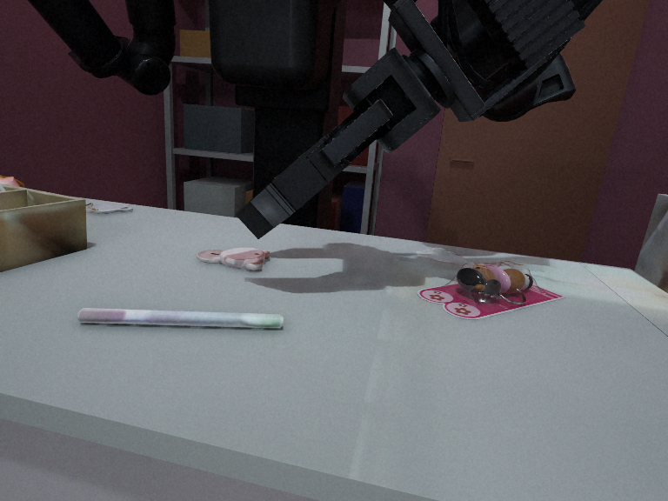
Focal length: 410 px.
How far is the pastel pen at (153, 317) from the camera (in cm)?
24.9
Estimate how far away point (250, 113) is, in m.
2.083
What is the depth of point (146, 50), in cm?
78.5
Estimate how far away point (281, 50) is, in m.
0.639
